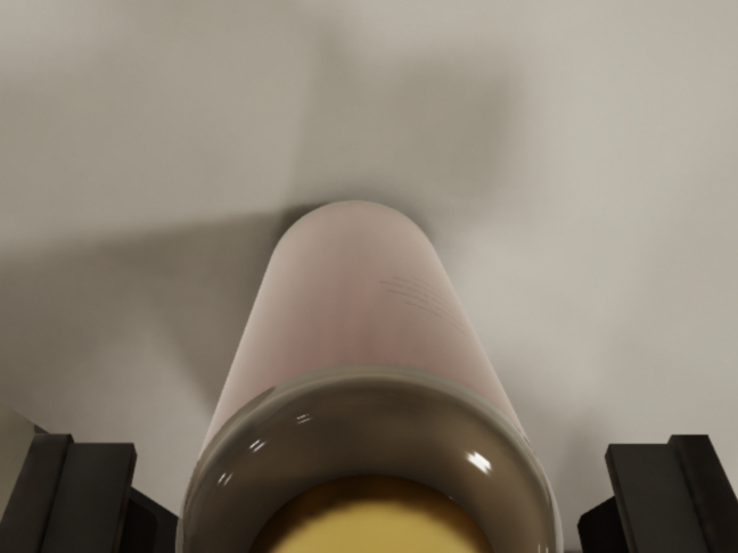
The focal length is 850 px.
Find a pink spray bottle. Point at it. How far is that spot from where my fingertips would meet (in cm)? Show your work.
Where the fingertips would meet: pixel (368, 449), depth ≈ 11.1 cm
Pink spray bottle: pixel (440, 477), depth ≈ 8.4 cm
Forward = object depth − fingertip depth = 8.4 − 11.1 = -2.7 cm
Right of the fingertips ≈ 0.6 cm
Down from the fingertips ≈ -0.2 cm
Straight-line distance = √(forward² + right² + down²) = √((-2.7)² + 0.6² + (-0.2)²) = 2.8 cm
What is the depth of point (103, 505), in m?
0.094
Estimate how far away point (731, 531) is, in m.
0.091
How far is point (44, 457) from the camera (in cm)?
9.8
